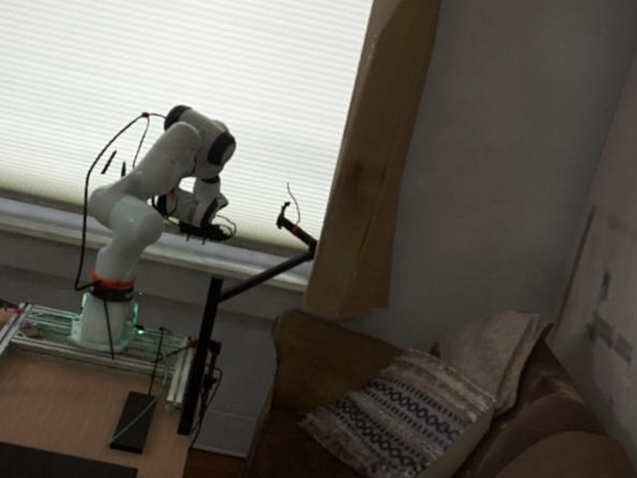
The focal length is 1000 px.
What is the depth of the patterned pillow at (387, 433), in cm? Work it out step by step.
Actual size: about 43.1 cm
Endpoints: (356, 472), (445, 363)
Apparent size = sqrt((445 - 356)^2 + (472 - 363)^2) = 141 px
Distance from the camera = focal length * actual size / apparent size = 1000 * 43.1 / 141 = 305.7 cm
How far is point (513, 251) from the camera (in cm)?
360.0
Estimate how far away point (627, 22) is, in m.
3.35
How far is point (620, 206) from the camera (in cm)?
323.5
